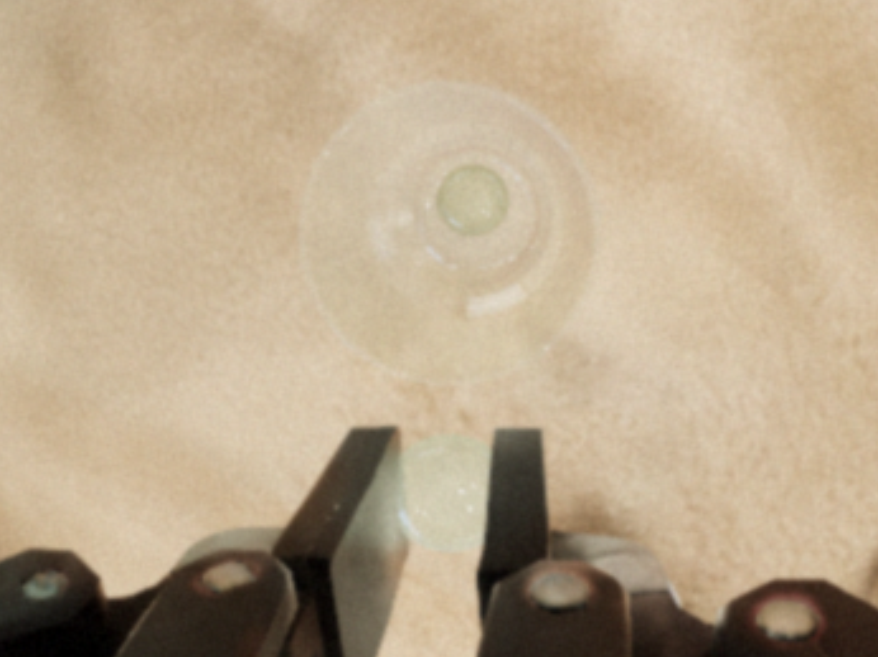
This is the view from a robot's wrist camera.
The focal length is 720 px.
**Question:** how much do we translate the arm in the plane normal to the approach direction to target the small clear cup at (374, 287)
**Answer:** left: 2.0 cm, up: 2.2 cm

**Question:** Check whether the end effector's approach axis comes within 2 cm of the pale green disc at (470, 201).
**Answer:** no

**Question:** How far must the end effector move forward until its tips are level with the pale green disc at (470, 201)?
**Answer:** 6.7 cm

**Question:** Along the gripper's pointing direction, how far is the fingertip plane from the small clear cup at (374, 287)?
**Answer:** 4.2 cm

